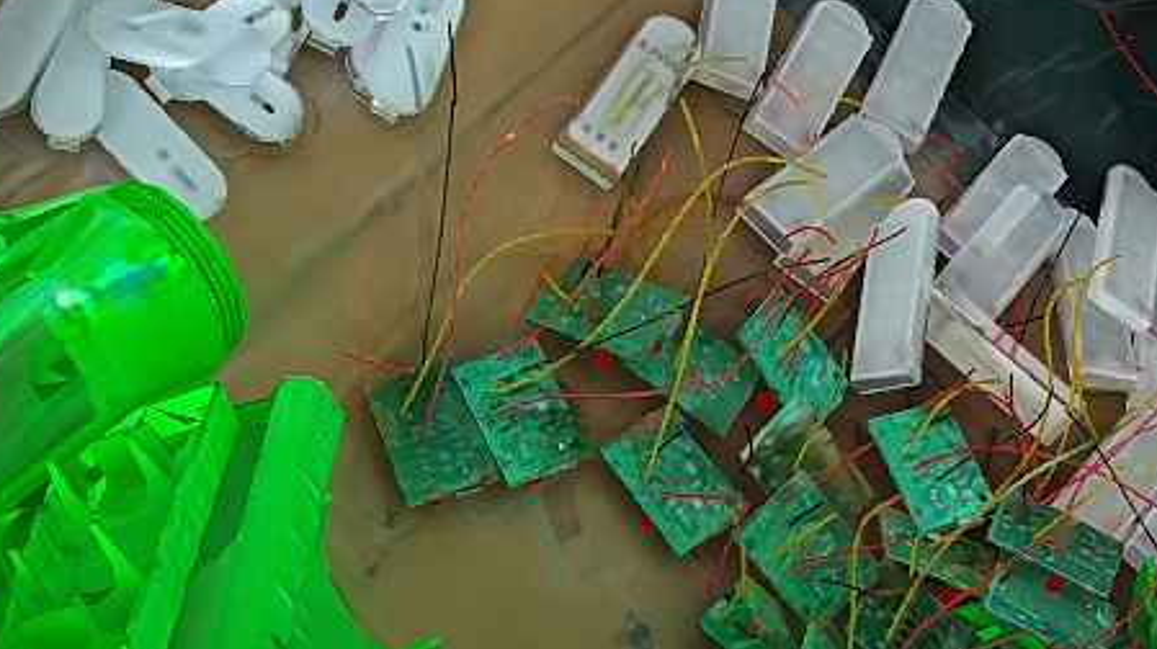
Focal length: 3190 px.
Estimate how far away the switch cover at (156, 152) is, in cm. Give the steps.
Actual size ≈ 4.1 cm
Edges: (107, 100), (214, 213)
Size in pixels = √((214 − 107)² + (213 − 100)²) = 156 px
Distance from the camera = focal length × actual size ÷ size in pixels = 3190 × 4.1 ÷ 156 = 83.8 cm
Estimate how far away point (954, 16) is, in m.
0.949
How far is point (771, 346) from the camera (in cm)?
86.3
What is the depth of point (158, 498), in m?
0.735
